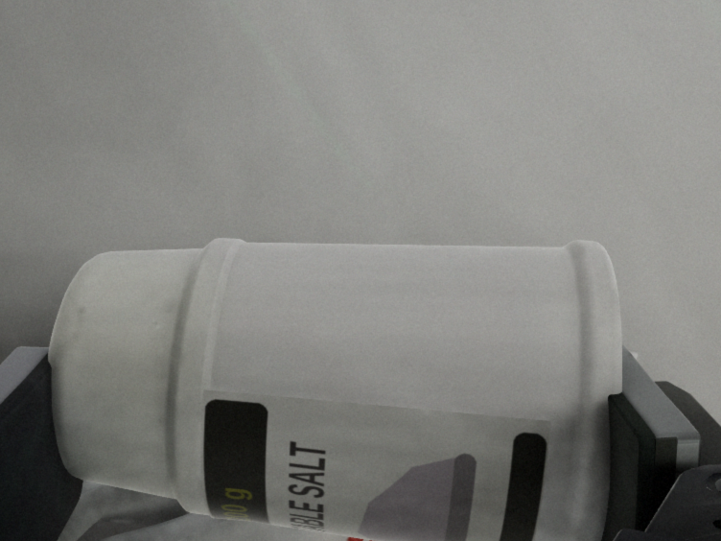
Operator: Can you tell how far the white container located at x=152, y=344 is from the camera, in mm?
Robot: 128 mm.
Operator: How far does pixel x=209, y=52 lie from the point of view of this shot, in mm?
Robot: 237 mm.
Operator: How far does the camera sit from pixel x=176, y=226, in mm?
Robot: 246 mm.
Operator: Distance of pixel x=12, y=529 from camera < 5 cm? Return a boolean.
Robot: False
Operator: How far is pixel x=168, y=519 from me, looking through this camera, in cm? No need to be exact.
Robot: 19 cm.
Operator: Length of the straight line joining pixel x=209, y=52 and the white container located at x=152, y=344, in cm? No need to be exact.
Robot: 12 cm.
